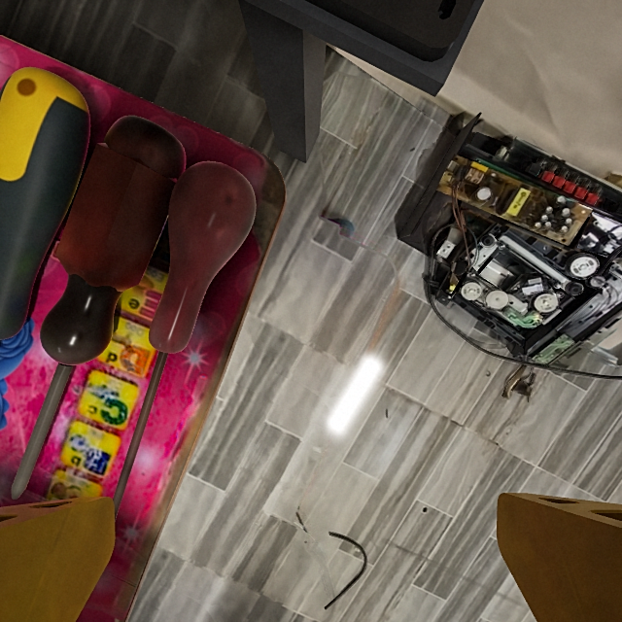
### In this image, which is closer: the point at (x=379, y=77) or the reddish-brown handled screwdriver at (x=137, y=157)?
The reddish-brown handled screwdriver at (x=137, y=157)

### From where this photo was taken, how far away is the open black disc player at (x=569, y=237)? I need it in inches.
14.7 in

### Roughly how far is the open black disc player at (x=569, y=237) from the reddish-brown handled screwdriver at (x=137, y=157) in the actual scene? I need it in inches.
17.0 in

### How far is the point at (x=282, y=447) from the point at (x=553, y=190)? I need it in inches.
19.6 in

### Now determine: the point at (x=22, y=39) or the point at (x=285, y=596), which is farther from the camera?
The point at (x=285, y=596)

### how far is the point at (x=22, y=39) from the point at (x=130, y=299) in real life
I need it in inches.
20.3 in

